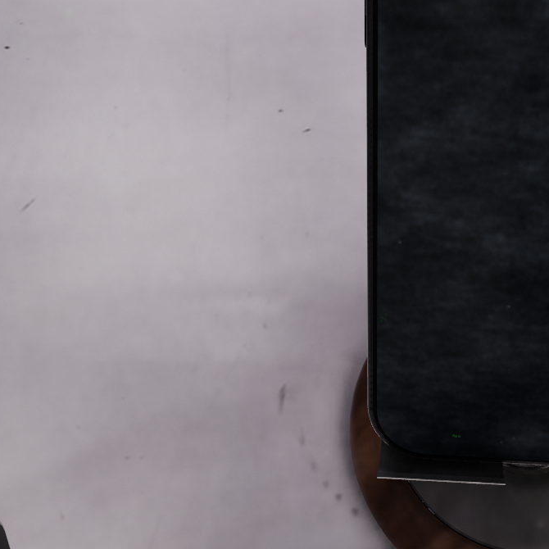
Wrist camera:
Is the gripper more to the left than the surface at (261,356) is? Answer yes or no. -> No.
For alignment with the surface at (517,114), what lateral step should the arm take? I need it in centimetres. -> 1.9 cm right.
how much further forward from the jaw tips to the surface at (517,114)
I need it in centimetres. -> Approximately 5.9 cm.
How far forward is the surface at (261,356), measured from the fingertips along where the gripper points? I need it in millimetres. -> Approximately 123 mm.
